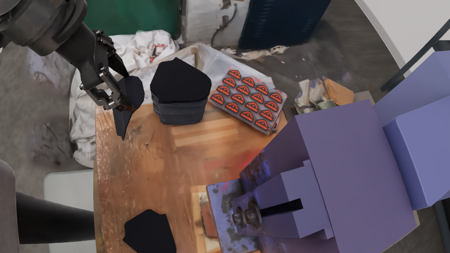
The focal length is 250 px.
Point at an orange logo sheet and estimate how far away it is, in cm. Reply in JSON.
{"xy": [226, 94], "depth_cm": 65.2}
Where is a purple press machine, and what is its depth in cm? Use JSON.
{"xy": [313, 198], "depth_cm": 16.3}
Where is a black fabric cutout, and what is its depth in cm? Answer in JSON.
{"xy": [157, 231], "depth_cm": 46.3}
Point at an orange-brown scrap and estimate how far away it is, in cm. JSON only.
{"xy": [336, 92], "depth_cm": 79.4}
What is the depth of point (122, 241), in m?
0.44
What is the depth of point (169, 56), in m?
1.16
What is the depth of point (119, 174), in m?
0.52
